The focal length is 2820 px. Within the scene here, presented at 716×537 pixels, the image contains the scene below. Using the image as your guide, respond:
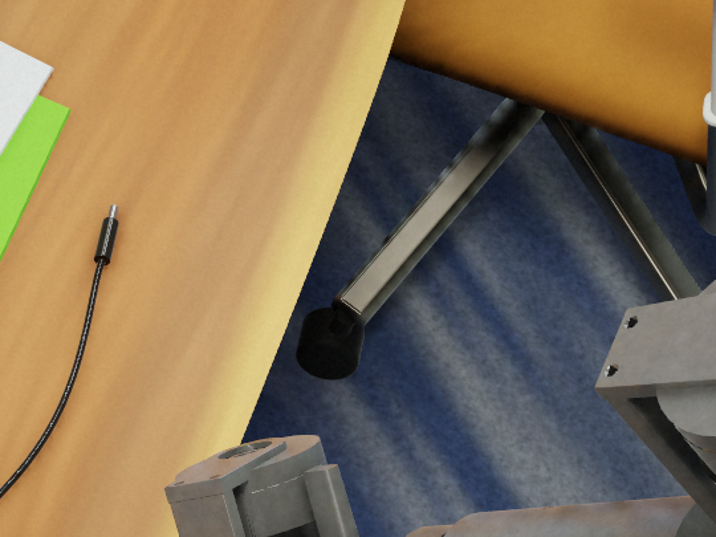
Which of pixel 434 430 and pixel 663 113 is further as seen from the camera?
pixel 434 430

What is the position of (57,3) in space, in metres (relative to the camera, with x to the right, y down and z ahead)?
(-0.182, -0.161, 1.712)

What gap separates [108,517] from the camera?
4.983 feet

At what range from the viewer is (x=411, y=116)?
2702mm

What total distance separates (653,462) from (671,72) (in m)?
0.446

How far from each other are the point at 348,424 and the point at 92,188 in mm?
866

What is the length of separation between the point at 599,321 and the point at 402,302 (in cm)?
19.6

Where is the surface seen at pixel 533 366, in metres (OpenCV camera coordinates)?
(0.160, 0.090, 2.577)

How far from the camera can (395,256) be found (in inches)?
97.19

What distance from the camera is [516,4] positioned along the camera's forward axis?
88.54 inches

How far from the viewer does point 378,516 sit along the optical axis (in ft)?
7.973

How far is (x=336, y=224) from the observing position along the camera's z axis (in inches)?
102.25

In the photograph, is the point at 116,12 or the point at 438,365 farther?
the point at 438,365

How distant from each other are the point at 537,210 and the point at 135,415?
117.0 centimetres

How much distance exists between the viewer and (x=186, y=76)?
1.711m

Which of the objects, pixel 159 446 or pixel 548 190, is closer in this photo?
pixel 159 446

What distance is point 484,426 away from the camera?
2.521 m

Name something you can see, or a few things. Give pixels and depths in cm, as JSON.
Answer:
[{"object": "green paper sheet", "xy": [13, 184], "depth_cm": 162.1}, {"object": "black cable", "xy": [109, 235], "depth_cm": 161.3}]
